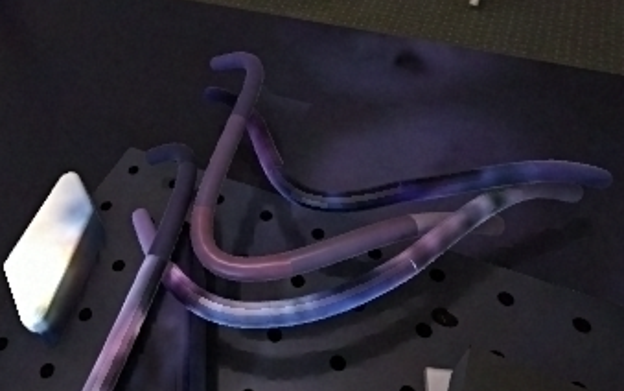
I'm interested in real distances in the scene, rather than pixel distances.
I'm wondering how far the spot at pixel (151, 172) is from the spot at pixel (59, 259).
Answer: approx. 7.1 cm
Calculate the distance from the spot at pixel (352, 78) to the spot at pixel (575, 316).
Answer: approx. 16.8 cm
Would you say the spot at pixel (352, 78) is behind the spot at pixel (151, 172), depth-wise, from the camera's view? Reply YES or NO.
Answer: YES
nearer the camera? the spot at pixel (374, 58) or the spot at pixel (612, 342)
Answer: the spot at pixel (612, 342)
Depth estimate for the spot at pixel (59, 259), please.
Answer: approx. 19.2 cm
I want to know how far the spot at pixel (575, 316) is from the camera.
Answer: approx. 21.6 cm
So how far away from us is the spot at pixel (566, 222) in this picture?
Answer: approx. 25.4 cm
